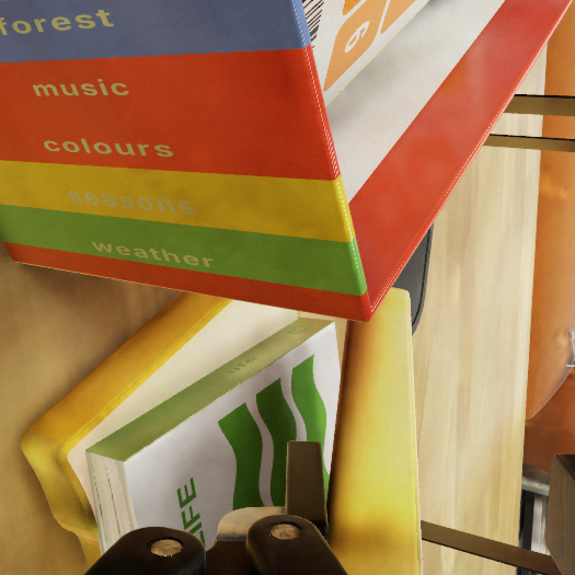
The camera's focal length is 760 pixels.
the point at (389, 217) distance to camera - 0.152 metres
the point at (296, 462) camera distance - 0.152 metres
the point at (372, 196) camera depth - 0.160 metres
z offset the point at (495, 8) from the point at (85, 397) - 0.031 metres
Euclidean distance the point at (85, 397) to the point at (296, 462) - 0.070 metres
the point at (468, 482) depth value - 0.538 metres
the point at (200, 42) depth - 0.110 metres
